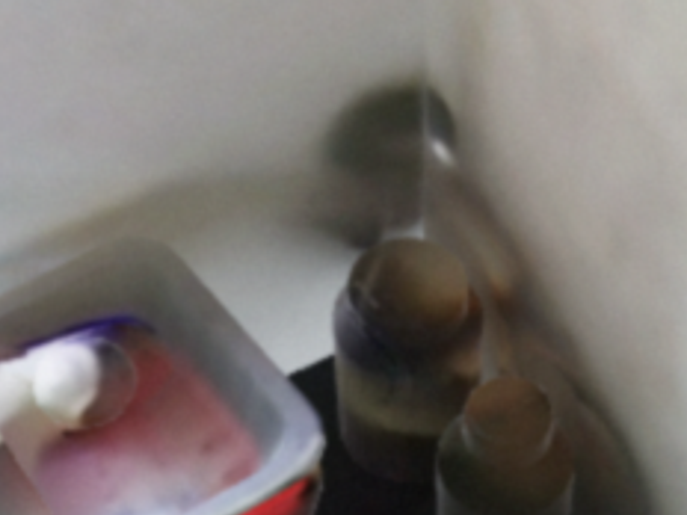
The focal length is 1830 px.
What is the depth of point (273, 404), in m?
0.723
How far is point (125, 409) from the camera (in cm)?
76.1
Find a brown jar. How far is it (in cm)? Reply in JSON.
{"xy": [401, 448], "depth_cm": 89.5}
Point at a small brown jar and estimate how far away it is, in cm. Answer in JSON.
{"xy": [498, 451], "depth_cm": 80.2}
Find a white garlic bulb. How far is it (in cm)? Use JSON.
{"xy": [90, 377], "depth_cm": 73.7}
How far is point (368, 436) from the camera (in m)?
0.896
